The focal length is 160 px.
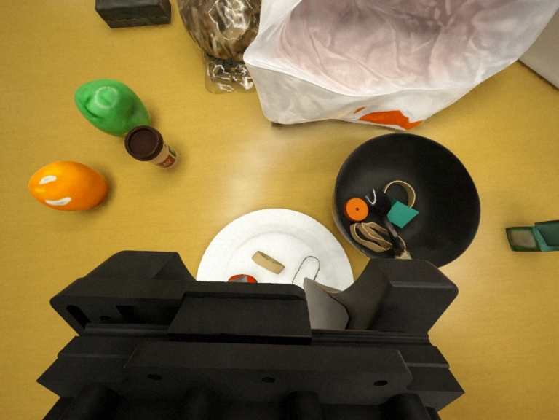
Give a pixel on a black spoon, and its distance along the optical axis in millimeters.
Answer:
(373, 199), 259 millimeters

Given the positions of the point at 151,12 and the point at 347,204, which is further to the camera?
the point at 151,12

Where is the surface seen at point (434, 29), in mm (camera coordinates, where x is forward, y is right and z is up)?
(298, 279, 325)

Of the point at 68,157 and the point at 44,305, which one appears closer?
the point at 44,305

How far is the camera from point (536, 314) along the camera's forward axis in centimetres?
23.5

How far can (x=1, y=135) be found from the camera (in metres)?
0.306

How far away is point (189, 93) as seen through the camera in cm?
30.7

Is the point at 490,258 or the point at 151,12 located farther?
the point at 151,12

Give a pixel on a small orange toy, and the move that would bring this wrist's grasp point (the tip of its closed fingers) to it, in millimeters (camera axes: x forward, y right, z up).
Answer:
[359,214], offset (92, 124, 60)

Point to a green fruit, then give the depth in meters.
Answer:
(114, 117), 0.239 meters

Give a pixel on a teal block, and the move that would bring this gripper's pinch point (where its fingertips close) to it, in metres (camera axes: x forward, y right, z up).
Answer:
(399, 214), offset (0.080, 0.175, 0.060)

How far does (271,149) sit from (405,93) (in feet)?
0.676

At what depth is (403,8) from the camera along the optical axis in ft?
1.016

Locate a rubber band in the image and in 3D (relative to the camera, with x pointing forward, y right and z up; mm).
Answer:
[373,246], at (227, 130, -50)

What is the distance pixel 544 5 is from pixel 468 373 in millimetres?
484

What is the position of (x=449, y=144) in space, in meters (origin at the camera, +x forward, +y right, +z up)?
(0.277, 0.286, 0.110)

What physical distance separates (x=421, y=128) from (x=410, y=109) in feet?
0.207

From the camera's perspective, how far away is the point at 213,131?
0.294 metres

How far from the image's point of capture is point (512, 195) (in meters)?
0.261

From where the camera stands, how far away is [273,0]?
0.191m

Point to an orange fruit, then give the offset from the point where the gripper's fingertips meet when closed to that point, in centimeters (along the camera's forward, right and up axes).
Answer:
(90, 189), offset (9.3, -28.1, 9.8)

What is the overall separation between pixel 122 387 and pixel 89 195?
34.4 centimetres

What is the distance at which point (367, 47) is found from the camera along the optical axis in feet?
0.988
